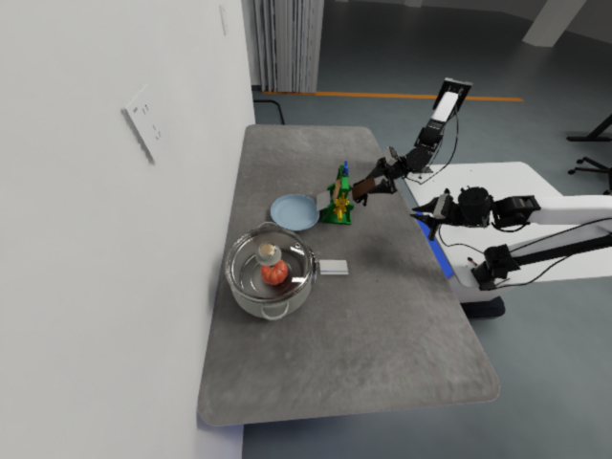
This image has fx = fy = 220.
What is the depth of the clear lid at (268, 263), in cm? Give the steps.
Real span ~ 23.2 cm
Edge pixels: (224, 263), (311, 263)
Span in the image = 311 - 224 = 87 px
Depth = focal length * real span / span in the image = 220 * 23.2 / 87 = 58.7 cm
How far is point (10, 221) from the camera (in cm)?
17.8
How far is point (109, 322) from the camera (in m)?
0.274
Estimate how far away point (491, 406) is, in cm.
117.0
